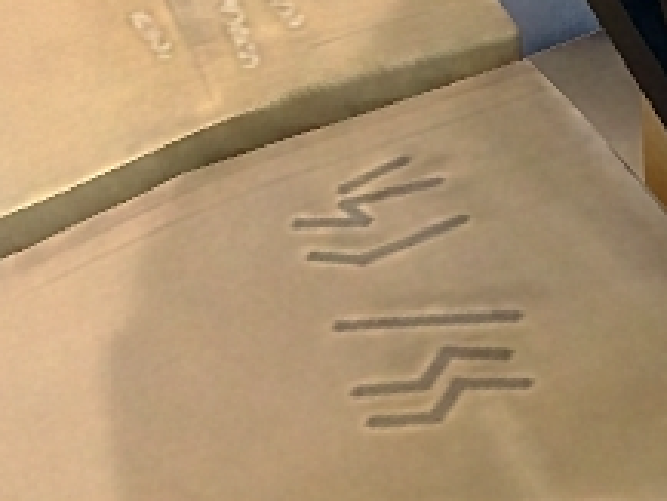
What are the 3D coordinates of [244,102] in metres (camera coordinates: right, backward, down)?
(-0.022, -0.274, -0.036)

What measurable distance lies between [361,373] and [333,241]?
3.6cm

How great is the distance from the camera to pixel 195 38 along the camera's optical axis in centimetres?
29.5

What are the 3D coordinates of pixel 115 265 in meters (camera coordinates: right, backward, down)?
(-0.049, -0.252, 0.004)

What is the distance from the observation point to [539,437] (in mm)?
200

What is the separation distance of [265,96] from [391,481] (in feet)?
0.36

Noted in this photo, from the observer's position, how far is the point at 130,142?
0.906 feet

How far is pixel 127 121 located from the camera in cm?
28.1

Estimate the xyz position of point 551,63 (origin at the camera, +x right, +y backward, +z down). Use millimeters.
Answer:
(110, -617, -98)

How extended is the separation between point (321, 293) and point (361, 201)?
26 millimetres

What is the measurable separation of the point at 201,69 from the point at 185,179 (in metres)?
0.04

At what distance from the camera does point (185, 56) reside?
0.29 meters

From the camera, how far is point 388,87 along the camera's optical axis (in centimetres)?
28.0

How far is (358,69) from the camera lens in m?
0.28

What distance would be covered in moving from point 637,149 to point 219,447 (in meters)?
0.39

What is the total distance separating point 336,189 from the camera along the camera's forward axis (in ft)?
0.83

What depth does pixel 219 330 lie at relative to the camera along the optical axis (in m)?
0.23
